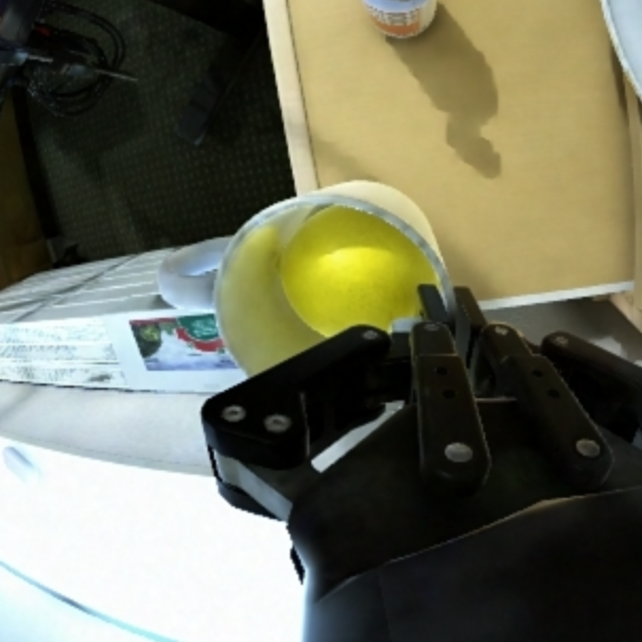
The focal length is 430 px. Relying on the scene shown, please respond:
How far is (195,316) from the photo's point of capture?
1.646 feet

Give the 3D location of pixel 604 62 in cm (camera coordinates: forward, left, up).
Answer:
(22.5, -21.0, 18.9)

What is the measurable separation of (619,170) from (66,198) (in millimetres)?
1444

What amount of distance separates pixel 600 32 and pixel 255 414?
1.126ft

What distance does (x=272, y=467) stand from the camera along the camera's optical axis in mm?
83

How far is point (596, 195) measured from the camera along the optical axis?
0.270 m

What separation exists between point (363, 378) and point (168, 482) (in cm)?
35.6

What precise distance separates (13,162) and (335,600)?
1.481 m

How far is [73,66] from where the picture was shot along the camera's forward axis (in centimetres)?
34.4

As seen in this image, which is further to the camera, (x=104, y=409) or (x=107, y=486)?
(x=104, y=409)

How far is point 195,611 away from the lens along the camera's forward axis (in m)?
0.548

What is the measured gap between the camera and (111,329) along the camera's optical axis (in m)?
0.549

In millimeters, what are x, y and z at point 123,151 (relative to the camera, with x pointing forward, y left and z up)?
(1076, 581, 464)

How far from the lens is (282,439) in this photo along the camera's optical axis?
0.264ft

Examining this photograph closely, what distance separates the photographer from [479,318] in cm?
13.3

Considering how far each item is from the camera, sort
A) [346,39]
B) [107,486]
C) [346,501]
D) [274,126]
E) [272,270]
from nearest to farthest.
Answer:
[346,501] < [272,270] < [346,39] < [107,486] < [274,126]

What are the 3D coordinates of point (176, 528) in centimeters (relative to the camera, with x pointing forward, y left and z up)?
(43.5, 16.8, -23.9)

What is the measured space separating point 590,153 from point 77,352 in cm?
69.4

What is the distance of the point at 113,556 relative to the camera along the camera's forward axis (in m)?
0.531

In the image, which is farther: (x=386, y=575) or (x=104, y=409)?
(x=104, y=409)

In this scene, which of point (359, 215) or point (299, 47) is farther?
point (299, 47)

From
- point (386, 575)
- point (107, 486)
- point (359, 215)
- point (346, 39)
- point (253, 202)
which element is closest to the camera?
point (386, 575)

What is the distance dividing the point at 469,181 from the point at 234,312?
212 mm
